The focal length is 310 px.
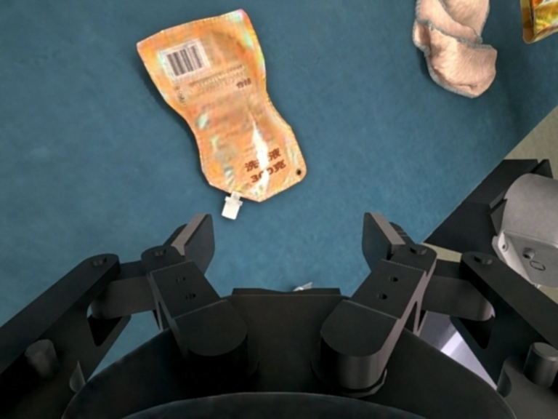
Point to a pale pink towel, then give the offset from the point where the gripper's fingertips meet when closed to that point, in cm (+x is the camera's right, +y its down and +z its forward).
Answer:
[446, 41], offset (20.0, -21.6, 22.5)

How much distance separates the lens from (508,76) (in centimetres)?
49.0

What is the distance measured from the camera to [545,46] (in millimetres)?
516

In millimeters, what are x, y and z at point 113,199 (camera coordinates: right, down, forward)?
(-156, -9, 295)

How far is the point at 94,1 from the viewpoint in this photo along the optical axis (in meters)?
0.268

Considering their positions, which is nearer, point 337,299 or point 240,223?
point 337,299

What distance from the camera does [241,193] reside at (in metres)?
0.330

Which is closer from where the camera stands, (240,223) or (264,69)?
(264,69)

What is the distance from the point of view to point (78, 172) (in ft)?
0.921

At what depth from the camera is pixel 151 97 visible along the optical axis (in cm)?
29.6

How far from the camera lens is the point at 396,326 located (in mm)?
64

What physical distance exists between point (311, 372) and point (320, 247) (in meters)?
0.335

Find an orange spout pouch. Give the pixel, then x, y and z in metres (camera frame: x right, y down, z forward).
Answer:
(235, 151), at (-0.043, -0.057, 0.308)

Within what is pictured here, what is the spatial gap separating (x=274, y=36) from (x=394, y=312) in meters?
0.338

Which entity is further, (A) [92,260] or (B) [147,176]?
(B) [147,176]

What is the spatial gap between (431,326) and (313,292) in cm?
52.2

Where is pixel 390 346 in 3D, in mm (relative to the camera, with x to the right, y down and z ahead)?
(23, 28, 63)

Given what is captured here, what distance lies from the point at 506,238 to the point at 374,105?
1.132 ft

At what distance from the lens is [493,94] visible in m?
0.482
